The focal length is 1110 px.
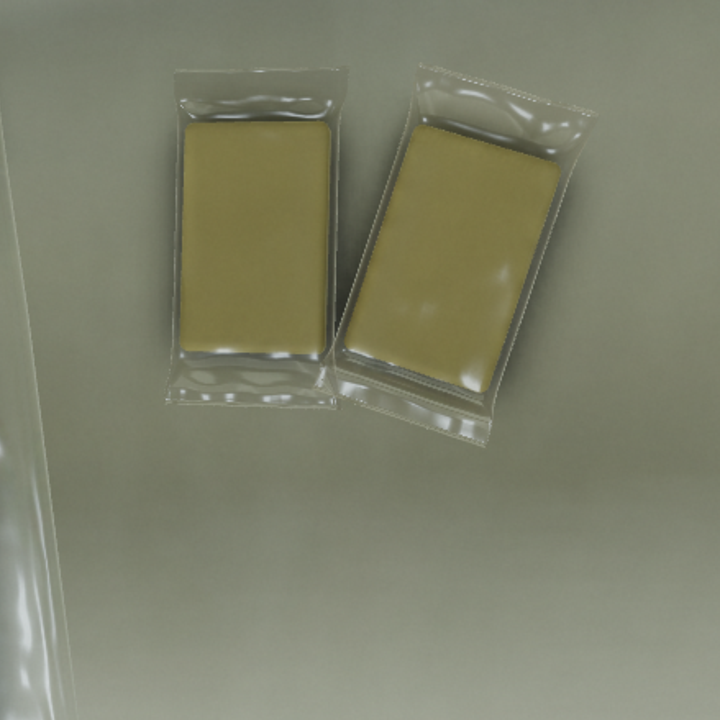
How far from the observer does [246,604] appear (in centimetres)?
26.2

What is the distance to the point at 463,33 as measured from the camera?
256 millimetres

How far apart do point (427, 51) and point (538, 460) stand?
96 millimetres

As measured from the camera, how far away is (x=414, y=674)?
0.259 meters

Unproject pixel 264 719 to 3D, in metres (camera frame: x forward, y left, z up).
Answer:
(0.262, 0.023, -0.084)

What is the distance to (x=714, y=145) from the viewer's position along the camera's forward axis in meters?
0.253

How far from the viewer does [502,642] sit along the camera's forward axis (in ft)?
0.844

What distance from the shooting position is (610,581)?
25.5 cm

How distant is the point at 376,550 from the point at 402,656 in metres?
0.025

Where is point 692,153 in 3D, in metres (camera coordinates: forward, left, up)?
(0.253, -0.072, 0.046)

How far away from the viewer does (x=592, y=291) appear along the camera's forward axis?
0.836 ft

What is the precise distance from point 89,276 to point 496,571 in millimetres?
117

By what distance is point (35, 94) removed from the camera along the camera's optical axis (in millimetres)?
264

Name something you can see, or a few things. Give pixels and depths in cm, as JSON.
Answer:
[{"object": "plastic packet", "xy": [422, 282], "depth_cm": 24.8}, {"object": "beige soap packet", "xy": [289, 130], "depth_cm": 24.9}]

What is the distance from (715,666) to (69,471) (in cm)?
15.2
